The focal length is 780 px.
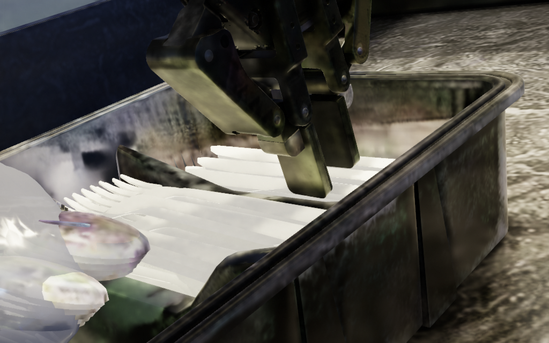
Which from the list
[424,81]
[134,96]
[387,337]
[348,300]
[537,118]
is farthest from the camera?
[537,118]

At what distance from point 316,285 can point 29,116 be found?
1.677 feet

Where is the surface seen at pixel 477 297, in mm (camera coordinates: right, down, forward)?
(88, 55, 338)

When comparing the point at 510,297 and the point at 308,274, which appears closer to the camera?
the point at 308,274

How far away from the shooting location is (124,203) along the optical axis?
363 mm

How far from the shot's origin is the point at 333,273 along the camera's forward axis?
0.866 feet

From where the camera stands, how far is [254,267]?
231 millimetres

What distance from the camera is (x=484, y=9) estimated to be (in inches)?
36.24

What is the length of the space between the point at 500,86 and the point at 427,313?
0.365 ft

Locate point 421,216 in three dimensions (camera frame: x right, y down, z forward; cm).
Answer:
(5.8, 1.8, 30.8)

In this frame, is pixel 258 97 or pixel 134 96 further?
pixel 134 96

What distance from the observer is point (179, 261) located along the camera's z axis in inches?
12.22

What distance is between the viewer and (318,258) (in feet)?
0.789

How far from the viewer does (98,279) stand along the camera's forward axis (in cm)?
29.0

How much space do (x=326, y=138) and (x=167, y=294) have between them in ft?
0.354

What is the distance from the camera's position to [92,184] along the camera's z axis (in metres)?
0.445

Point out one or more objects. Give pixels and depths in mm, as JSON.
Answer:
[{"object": "disposable fork", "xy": [251, 222], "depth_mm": 310}, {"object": "disposable utensil", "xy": [257, 153], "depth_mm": 439}]

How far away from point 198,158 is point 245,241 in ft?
0.470
